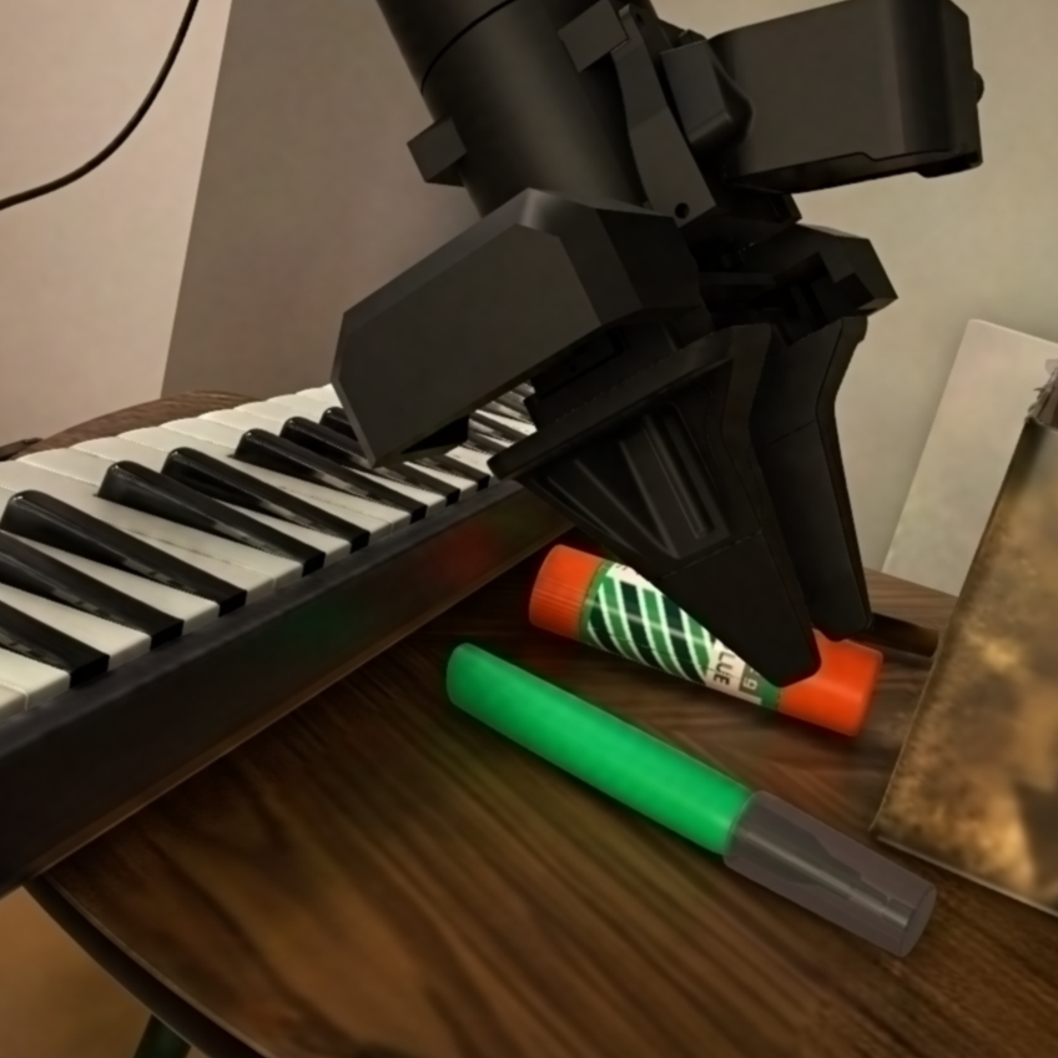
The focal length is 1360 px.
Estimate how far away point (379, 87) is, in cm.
207.0
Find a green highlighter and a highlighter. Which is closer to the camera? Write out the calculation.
Green highlighter: pixel (683, 807), depth ≈ 30.1 cm
Highlighter: pixel (902, 641), depth ≈ 46.0 cm
Depths: 30.1 < 46.0
Closer: green highlighter
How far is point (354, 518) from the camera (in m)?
0.335
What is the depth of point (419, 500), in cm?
36.1
